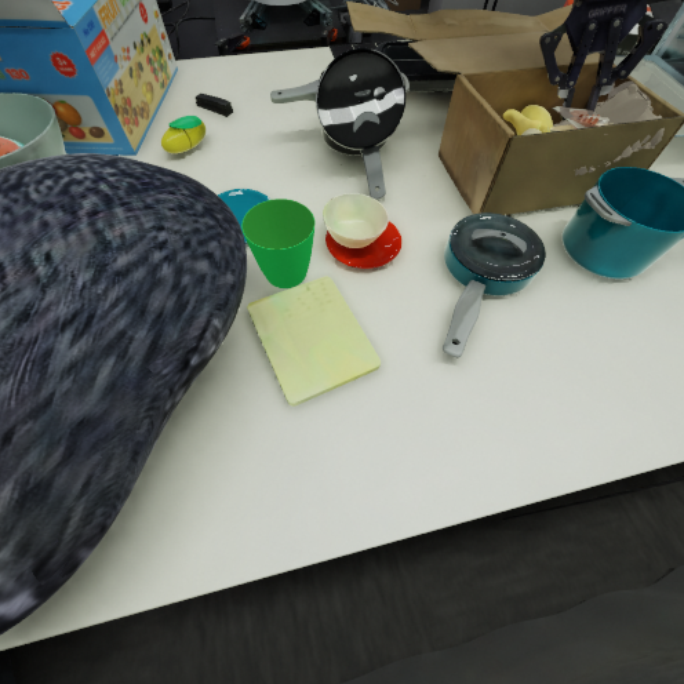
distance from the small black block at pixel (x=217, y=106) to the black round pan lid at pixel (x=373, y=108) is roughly 30cm
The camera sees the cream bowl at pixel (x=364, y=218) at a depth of 48cm.
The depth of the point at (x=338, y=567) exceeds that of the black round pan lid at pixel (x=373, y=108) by 45cm.
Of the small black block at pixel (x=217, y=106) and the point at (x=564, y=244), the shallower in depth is the point at (x=564, y=244).
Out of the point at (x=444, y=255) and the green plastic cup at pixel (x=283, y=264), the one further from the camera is the point at (x=444, y=255).
